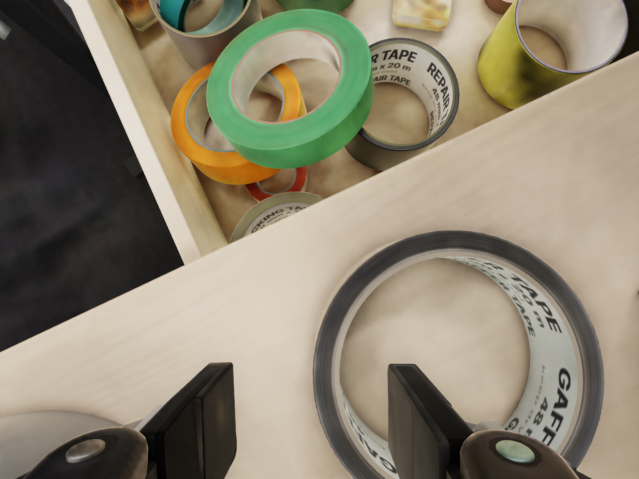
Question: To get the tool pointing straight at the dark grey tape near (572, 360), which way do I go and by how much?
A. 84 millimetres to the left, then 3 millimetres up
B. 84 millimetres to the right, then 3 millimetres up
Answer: B. 84 millimetres to the right, then 3 millimetres up

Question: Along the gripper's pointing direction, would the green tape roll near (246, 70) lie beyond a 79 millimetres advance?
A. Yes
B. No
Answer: A. Yes

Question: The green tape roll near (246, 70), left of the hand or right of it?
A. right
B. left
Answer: B. left

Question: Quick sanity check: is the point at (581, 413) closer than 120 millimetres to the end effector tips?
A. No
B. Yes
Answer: B. Yes

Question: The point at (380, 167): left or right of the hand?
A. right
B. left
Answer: A. right

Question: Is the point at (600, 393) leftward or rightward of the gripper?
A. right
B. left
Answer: A. right

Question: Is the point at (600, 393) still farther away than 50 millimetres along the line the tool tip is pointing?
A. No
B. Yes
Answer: A. No

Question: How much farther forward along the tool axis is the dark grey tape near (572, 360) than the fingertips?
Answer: 24 millimetres.

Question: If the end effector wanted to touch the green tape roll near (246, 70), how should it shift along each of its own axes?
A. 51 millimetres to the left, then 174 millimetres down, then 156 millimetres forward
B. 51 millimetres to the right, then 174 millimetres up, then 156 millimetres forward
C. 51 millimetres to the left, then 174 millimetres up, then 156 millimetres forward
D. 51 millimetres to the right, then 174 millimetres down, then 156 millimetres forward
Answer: C. 51 millimetres to the left, then 174 millimetres up, then 156 millimetres forward

